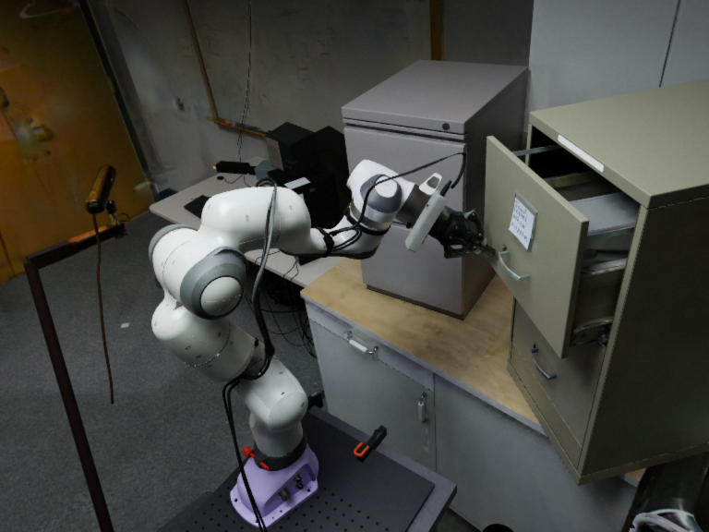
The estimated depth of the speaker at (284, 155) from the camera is 2.2 m.
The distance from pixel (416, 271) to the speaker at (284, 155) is 0.8 m.
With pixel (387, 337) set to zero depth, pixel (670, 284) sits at -0.8 m.
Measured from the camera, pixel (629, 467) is 1.2 m away.
